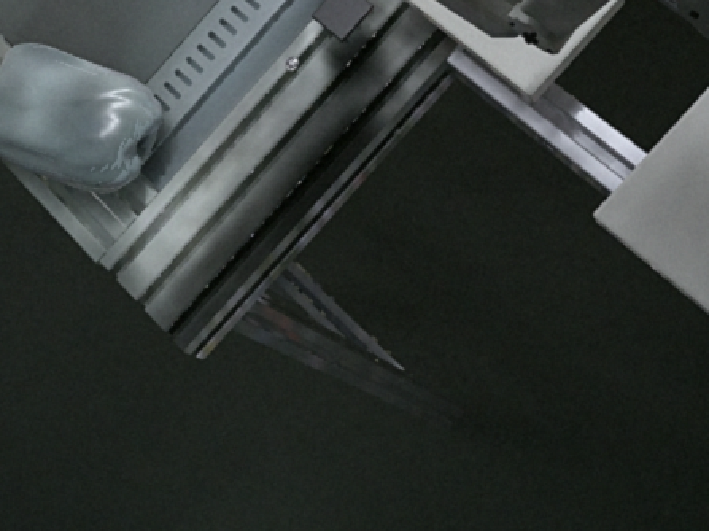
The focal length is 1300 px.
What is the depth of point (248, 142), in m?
0.817
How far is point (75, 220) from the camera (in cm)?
85.1
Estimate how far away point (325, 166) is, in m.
0.803
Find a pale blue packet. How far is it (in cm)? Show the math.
Pixel: (110, 113)
Edge pixels: (46, 176), (88, 62)
Apparent span = √((88 - 46)² + (176 - 62)²) = 121 px
Physical span ≈ 7.9 cm
Distance = focal length · physical span / apparent span = 1300 · 7.9 / 121 = 84.9 cm
